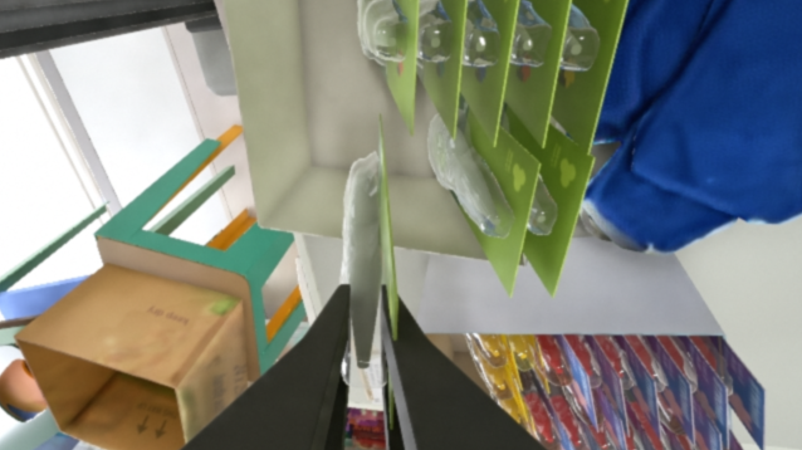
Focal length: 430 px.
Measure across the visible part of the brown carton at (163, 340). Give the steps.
True size ≈ 39.4 cm
Edges: (56, 425), (223, 294)
Size in the image = √((223 − 56)² + (425 − 294)²) = 212 px
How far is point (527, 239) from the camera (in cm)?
19.1
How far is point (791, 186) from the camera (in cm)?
19.3
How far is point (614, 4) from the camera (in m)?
0.121
